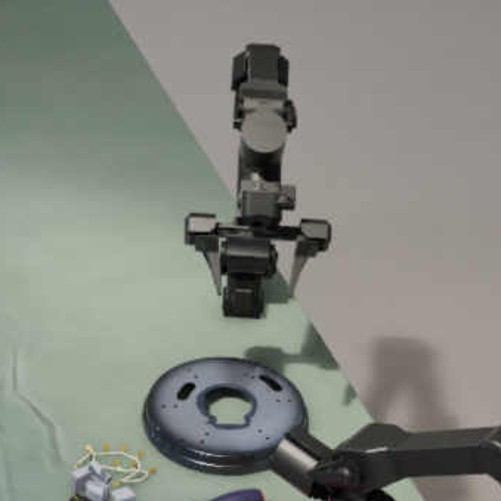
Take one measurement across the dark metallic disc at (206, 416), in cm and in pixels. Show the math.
Physical size: about 23.7 cm
Opposite edges: (141, 416), (308, 416)
Size in pixels = 308 - 141 = 167 px
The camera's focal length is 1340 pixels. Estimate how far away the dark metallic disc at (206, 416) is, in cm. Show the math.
Distance = focal length * physical size / size in pixels = 1340 * 23.7 / 167 = 190.2 cm
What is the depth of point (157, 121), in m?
2.643
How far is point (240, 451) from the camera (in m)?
1.844
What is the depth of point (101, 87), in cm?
273.9
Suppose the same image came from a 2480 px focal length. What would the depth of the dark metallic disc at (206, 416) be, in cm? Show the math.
Distance = focal length * physical size / size in pixels = 2480 * 23.7 / 167 = 352.0 cm
